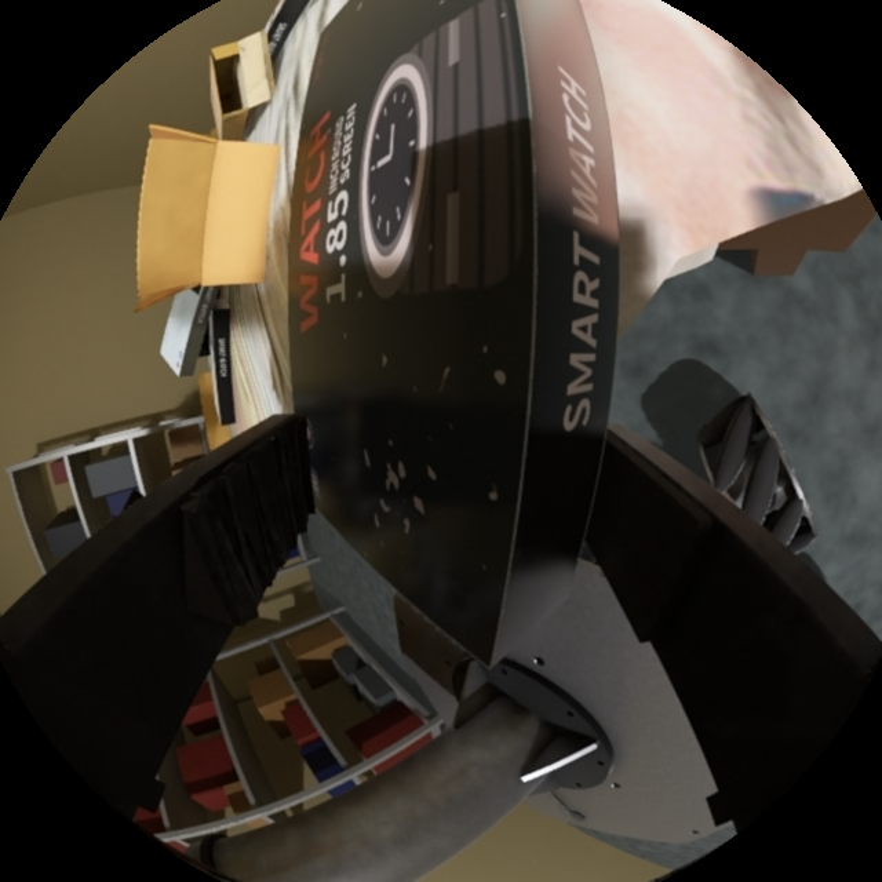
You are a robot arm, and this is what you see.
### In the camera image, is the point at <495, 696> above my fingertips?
No.

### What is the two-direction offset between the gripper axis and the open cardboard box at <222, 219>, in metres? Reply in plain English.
To center the open cardboard box at <222, 219> on the tool axis, the gripper moves 0.169 metres to the left and 0.132 metres up.

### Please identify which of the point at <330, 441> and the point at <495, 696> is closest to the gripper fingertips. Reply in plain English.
Of the point at <330, 441> and the point at <495, 696>, the fingers are closer to the point at <330, 441>.

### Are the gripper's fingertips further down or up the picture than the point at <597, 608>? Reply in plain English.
The gripper's fingertips are further up in the picture.

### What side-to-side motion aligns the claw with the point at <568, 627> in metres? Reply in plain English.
The horizontal offset in the image from the tool tip to the point at <568, 627> is 0.103 metres to the right.

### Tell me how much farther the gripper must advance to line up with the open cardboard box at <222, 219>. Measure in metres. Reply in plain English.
Along the gripper's pointing direction, the open cardboard box at <222, 219> lies ahead of the fingertips by 0.146 metres.

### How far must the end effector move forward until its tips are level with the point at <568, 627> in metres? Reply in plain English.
Along the gripper's pointing direction, the point at <568, 627> lies ahead of the fingertips by 0.097 metres.

